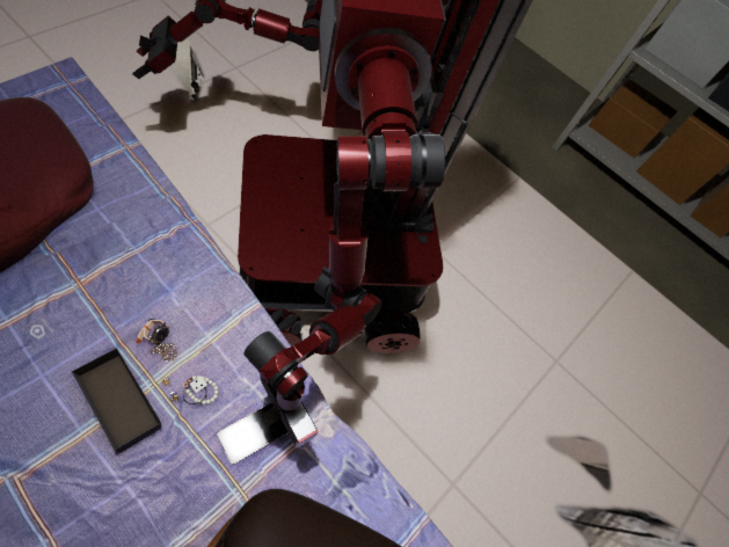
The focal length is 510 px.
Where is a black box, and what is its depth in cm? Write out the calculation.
Location: (118, 418)
Edge pixels: (95, 359), (140, 440)
Size in the image = √((140 − 95)² + (440 − 359)²) = 93 px
Actual size ≈ 20.9 cm
Distance = focal length × actual size / size in the image = 510 × 20.9 / 93 = 114.6 cm
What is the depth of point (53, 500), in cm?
100.7
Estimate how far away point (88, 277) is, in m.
1.225
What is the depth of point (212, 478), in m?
1.080
